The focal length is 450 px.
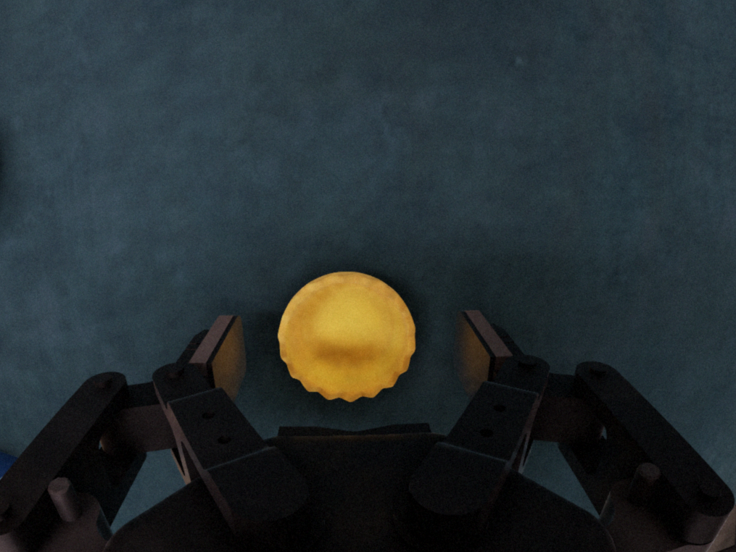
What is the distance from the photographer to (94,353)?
0.17 m

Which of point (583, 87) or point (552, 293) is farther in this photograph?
point (552, 293)

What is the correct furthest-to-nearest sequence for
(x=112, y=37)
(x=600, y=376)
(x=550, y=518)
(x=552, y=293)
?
1. (x=552, y=293)
2. (x=112, y=37)
3. (x=600, y=376)
4. (x=550, y=518)

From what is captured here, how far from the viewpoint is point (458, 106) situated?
0.495ft

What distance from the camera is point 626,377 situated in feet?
0.62

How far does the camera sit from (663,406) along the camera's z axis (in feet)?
0.65

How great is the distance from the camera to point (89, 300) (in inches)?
6.42

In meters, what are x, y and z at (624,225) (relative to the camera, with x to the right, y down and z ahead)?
(0.106, -0.021, 0.167)

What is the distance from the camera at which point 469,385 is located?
0.446 feet

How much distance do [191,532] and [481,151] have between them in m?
0.15

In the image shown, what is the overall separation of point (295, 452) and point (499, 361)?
6.2cm

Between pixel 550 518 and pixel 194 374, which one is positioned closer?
pixel 550 518

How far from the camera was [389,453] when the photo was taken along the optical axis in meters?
0.08

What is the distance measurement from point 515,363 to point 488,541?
2.30 inches

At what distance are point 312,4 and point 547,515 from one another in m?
0.16

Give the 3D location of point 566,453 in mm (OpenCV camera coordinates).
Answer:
(53, 46, 106)

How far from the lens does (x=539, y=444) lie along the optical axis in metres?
0.20
